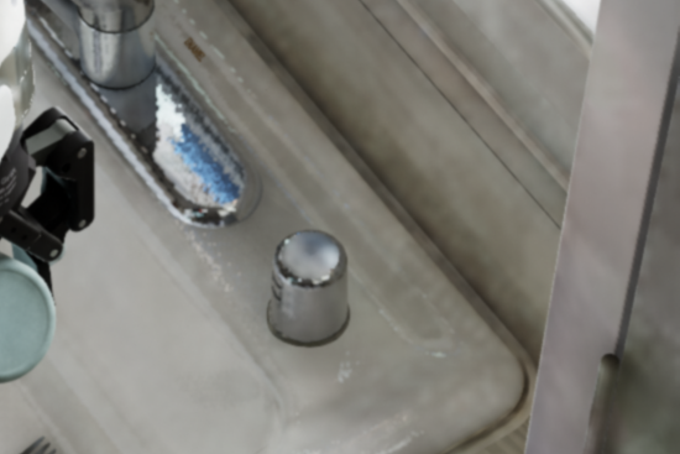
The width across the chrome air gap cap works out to 0.04 m.
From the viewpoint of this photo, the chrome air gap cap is 1.73 m away.
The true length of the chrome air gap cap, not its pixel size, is 0.07 m.
